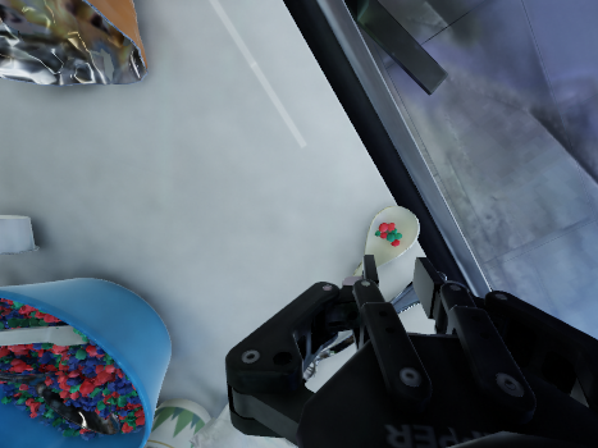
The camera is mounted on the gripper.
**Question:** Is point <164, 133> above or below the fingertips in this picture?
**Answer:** Above

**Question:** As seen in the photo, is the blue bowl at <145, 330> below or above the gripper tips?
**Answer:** Below

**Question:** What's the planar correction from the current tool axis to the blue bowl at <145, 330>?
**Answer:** Left: 19.3 cm, down: 6.5 cm

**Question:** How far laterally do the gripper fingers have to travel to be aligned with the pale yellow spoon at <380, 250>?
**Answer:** Left: 0.4 cm

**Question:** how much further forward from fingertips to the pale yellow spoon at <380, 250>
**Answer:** 3.1 cm

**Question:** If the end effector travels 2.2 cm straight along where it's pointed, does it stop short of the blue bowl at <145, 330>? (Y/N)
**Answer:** N

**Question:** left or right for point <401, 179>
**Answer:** Right

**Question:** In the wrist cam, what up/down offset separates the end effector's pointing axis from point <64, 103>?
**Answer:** Up: 10.7 cm

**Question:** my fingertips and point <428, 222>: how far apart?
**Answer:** 10.1 cm

